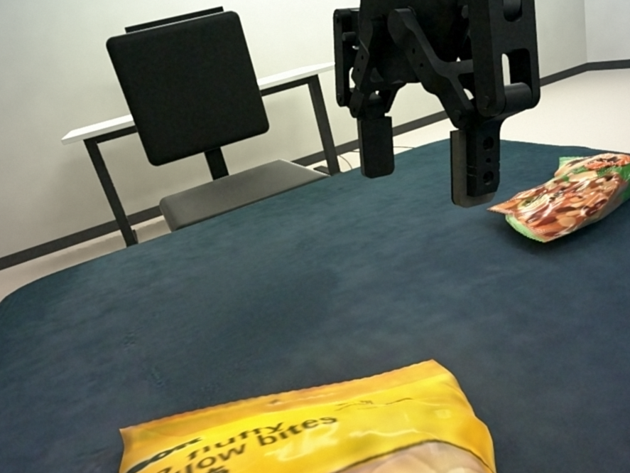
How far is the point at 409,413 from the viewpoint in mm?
194

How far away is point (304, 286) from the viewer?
434 mm

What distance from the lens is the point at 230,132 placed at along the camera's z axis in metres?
1.71

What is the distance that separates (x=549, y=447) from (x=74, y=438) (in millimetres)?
277

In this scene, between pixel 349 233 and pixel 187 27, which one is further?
pixel 187 27

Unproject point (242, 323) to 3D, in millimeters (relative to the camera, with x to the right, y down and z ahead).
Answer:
(-59, 70, 400)

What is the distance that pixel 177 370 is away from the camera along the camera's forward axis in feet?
1.18

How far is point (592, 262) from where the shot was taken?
0.35m

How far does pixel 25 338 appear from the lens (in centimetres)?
48.0

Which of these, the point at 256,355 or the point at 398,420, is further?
the point at 256,355

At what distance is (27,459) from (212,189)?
52.74 inches

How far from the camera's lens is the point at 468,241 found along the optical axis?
43.6cm

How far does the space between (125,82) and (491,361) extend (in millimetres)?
1551

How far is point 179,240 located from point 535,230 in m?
0.44

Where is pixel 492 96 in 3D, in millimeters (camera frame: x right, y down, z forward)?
(73, -57, 200)

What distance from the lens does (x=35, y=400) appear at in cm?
36.9

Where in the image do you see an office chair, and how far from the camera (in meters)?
(189,70), 1.611 meters

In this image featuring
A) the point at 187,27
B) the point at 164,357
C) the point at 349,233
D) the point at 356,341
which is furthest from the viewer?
the point at 187,27

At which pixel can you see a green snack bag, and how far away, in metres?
[565,205], 0.401 metres
